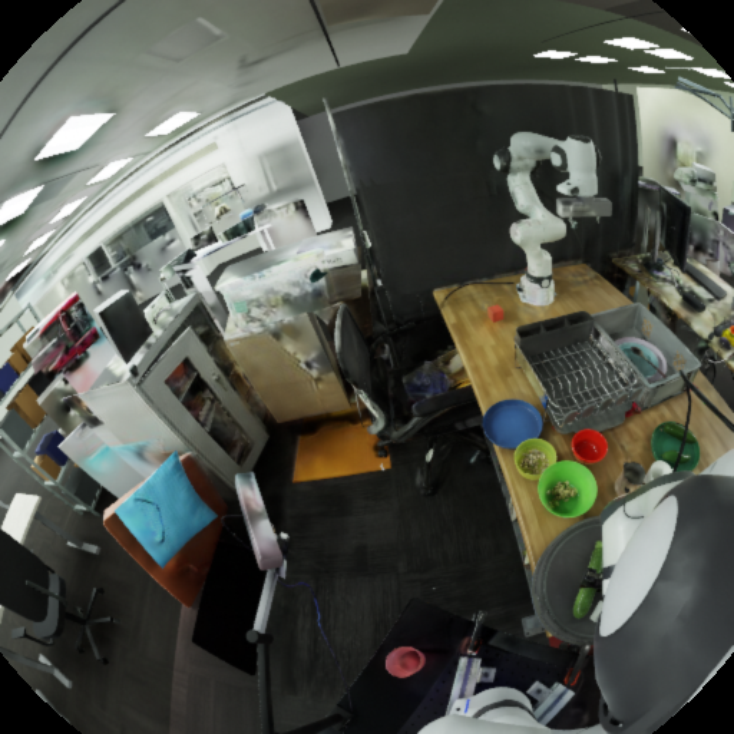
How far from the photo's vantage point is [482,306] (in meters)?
1.403

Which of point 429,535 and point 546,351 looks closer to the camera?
point 546,351

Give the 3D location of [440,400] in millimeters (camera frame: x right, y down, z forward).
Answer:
(280, 128, 1189)

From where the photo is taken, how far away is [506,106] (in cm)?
101.1

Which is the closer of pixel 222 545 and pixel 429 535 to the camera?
pixel 429 535

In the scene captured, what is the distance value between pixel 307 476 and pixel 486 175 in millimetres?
1945

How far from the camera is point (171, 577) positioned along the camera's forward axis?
1.247 m

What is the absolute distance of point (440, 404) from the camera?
1.174 meters

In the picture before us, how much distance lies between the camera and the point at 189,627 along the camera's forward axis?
1218mm

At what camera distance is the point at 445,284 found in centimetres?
162.0

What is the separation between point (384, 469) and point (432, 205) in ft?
4.693

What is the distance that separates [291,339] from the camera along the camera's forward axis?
183.7 cm

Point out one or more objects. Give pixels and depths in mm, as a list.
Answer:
- bright green bowl (552,475): 707 mm
- grey dish rack (588,409): 714 mm
- blue plate (508,432): 887 mm
- red cup (399,667): 482 mm
- grey plastic bin (661,336): 827 mm

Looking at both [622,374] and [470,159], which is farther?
[470,159]

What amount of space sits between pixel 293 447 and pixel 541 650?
6.225 ft

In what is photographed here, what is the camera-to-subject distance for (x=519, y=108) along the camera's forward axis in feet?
3.314

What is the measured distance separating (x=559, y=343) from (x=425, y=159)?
96.5 cm

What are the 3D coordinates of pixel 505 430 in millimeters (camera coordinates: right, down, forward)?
(418, 193, 894)
